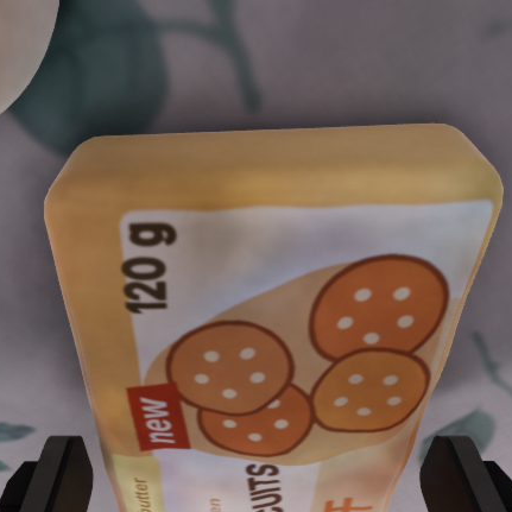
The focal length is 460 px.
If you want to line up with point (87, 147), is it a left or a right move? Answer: left
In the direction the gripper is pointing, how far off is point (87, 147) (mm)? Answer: approx. 7 mm
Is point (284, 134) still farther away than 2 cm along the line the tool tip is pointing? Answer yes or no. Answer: no
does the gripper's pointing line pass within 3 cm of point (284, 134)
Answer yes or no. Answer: no
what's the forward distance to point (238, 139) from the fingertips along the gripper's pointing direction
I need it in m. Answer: approx. 0.007 m
